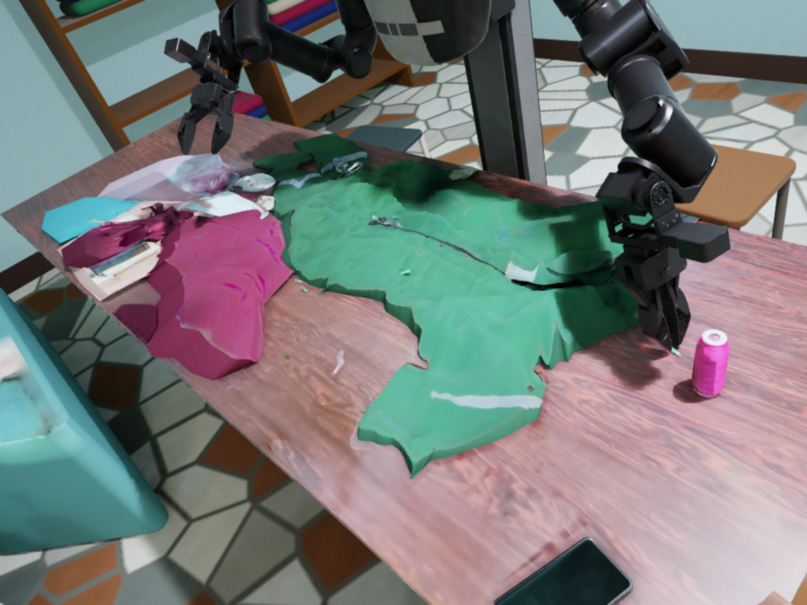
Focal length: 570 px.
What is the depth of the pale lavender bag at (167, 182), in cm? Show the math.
Physical size ≈ 12.8 cm
Edge pixels: (163, 160), (171, 201)
Apparent size = √((171 - 163)² + (201 - 160)²) = 42 px
Distance from the camera = focal length · physical size / apparent size = 570 · 12.8 / 42 = 173.7 cm
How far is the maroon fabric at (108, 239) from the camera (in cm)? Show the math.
Physical size ≈ 36.8 cm
Edge pixels: (63, 256), (187, 211)
Apparent size = √((187 - 63)² + (256 - 211)²) = 132 px
Distance from the camera = focal length · physical size / apparent size = 570 · 36.8 / 132 = 158.9 cm
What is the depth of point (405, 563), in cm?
74.5
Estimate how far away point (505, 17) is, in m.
1.244
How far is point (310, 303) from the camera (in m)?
1.209
